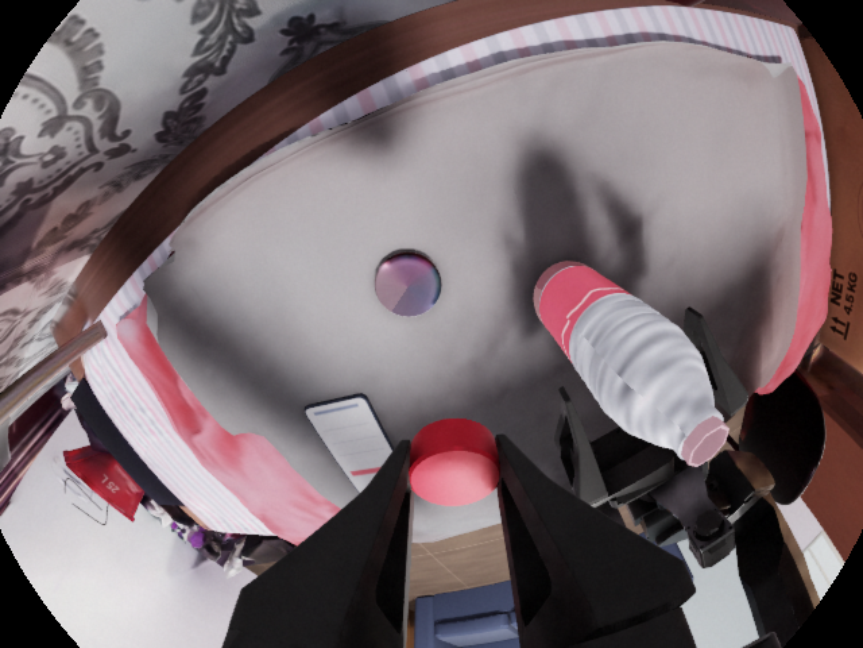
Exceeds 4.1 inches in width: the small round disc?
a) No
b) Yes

a) No

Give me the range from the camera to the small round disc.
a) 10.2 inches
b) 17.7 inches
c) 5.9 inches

a) 10.2 inches

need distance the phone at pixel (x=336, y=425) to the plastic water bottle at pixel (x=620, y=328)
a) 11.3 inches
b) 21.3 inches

a) 11.3 inches

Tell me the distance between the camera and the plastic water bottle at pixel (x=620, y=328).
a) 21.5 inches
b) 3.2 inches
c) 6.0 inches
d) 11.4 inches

c) 6.0 inches

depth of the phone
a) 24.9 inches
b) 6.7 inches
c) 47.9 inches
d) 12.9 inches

d) 12.9 inches

